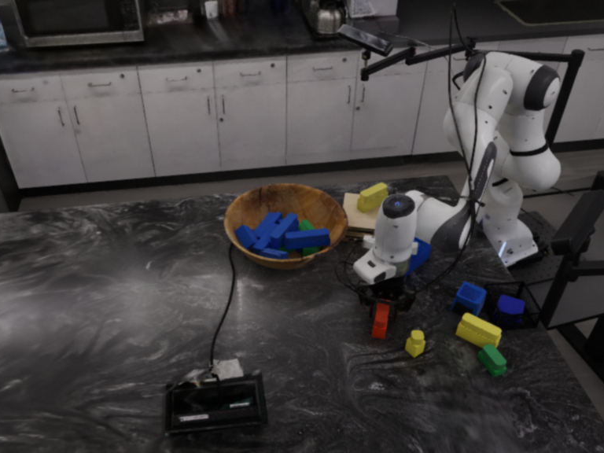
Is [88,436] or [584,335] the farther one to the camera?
[584,335]

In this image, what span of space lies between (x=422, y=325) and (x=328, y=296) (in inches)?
9.90

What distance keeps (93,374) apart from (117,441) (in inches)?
7.54

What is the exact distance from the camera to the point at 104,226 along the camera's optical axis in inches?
68.61

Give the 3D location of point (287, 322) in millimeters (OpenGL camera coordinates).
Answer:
(-38, -244, -1469)

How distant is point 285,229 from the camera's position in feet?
5.368

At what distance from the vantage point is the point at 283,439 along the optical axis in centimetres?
122.2

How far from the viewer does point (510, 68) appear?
1.348m

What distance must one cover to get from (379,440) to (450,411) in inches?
7.00

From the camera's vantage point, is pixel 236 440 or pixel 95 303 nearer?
pixel 236 440

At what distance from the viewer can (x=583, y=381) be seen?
2.543m

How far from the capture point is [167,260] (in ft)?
5.353

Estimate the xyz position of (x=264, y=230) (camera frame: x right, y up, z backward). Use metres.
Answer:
(-0.110, -0.013, -1.686)

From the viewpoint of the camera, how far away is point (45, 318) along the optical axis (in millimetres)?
1453

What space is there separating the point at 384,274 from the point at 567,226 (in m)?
0.424

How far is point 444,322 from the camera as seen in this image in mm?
1486

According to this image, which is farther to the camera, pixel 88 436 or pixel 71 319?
pixel 71 319
